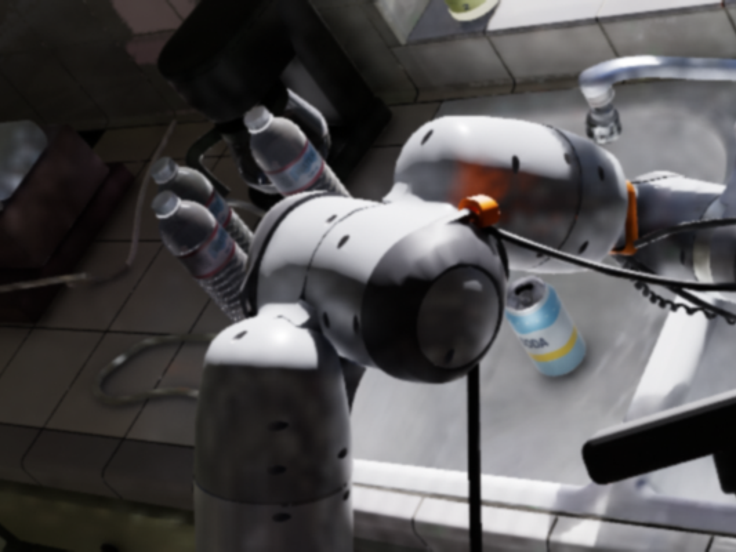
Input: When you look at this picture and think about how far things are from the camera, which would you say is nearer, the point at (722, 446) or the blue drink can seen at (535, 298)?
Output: the point at (722, 446)
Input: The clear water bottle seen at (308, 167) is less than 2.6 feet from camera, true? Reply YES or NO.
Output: NO
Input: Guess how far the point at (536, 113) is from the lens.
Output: 5.8 feet
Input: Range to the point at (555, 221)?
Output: 3.5 feet
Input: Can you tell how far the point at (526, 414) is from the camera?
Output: 5.9 feet
